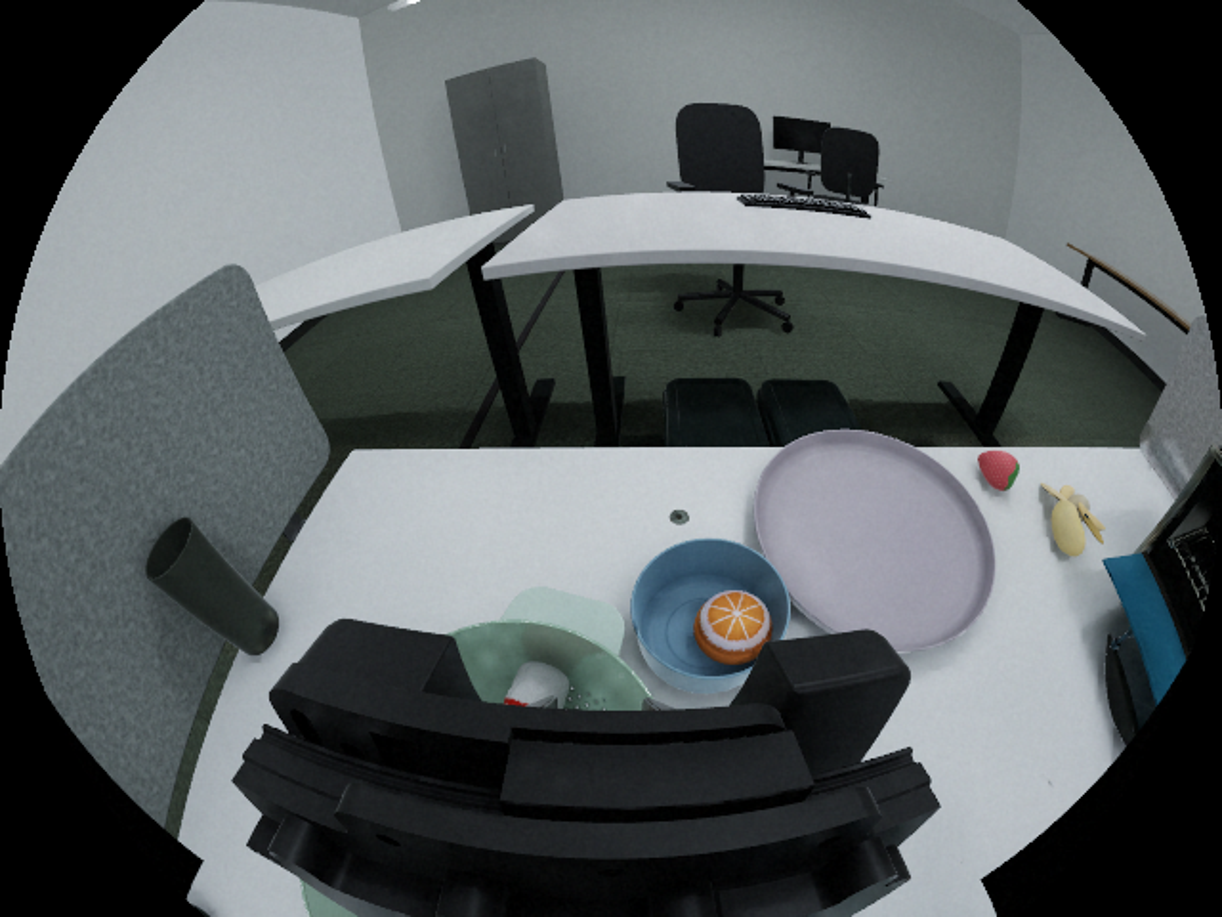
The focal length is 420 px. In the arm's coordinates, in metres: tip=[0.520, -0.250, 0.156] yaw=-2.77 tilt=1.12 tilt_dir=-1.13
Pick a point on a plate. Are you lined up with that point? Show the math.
Plate: at (869, 537)
Spot straight below the gripper: (624, 752)
Offset right in the image ≈ 0.240 m
Offset up in the image ≈ 0.169 m
Image right, in the arm's axes = (cos(yaw), sin(yaw)) = (cos(-2.77), sin(-2.77)) = (-0.932, -0.363)
Image up, in the arm's axes = (-sin(yaw), cos(yaw)) = (0.363, -0.932)
Move = offset right × image right + offset up × image up = 0.240 × (-0.932, -0.363) + 0.169 × (0.363, -0.932) = (-0.162, -0.245) m
New position = tip + move = (0.520, -0.250) + (-0.162, -0.245) = (0.358, -0.495) m
Distance to move = √((-0.162)² + (-0.245)²) = 0.294 m
Lined up (within 0.02 m)? 0.294 ≥ 0.02, so no
